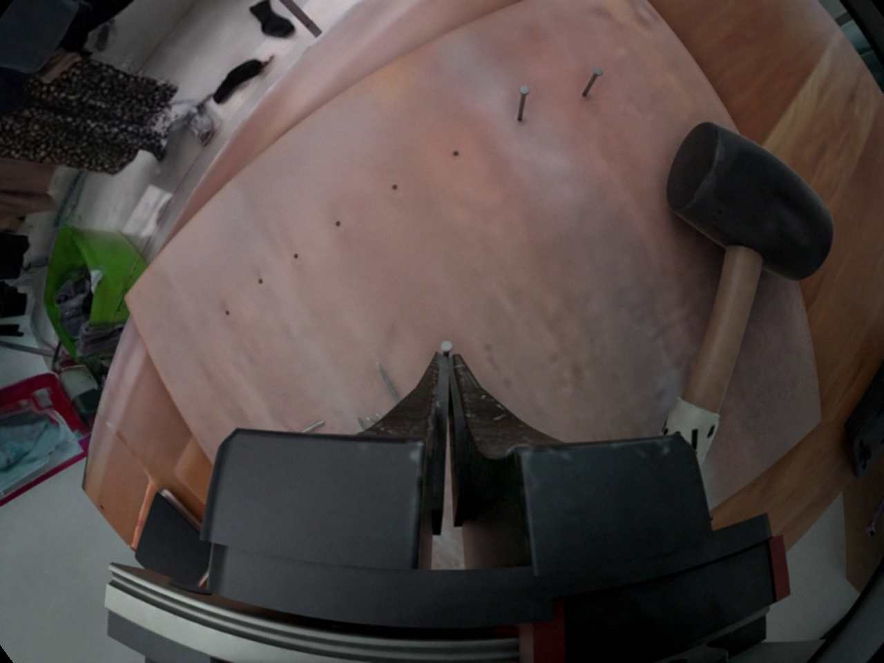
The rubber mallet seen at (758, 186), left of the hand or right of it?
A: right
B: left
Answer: A
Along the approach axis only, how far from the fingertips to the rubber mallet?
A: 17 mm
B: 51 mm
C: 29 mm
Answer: C
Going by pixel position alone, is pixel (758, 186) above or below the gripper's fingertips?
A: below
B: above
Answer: B
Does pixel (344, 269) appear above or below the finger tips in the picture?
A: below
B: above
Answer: B
